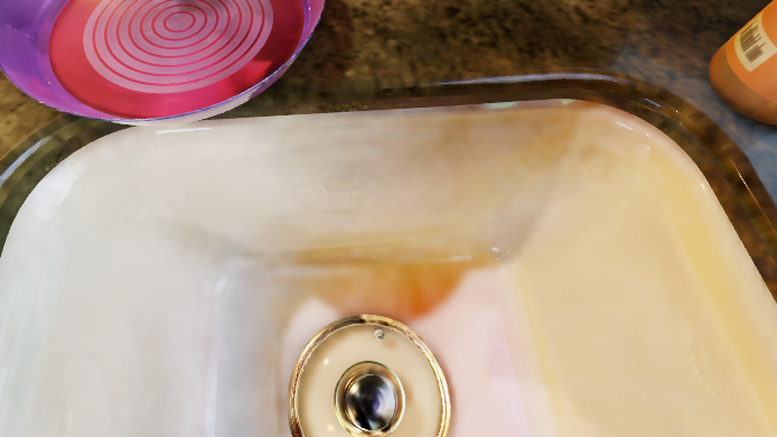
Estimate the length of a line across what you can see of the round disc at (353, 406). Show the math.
Physical size ≈ 15.5 cm
Edge pixels: (286, 406), (450, 406)
Size in pixels = 450 - 286 = 164 px
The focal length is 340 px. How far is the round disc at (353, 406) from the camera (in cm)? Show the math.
Distance from the camera = focal length × physical size / size in pixels = 340 × 15.5 / 164 = 32.1 cm
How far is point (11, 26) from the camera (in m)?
0.197
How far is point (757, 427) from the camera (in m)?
0.180
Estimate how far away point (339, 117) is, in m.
0.226
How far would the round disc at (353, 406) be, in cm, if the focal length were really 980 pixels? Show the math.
Distance from the camera = focal length × physical size / size in pixels = 980 × 15.5 / 164 = 92.6 cm
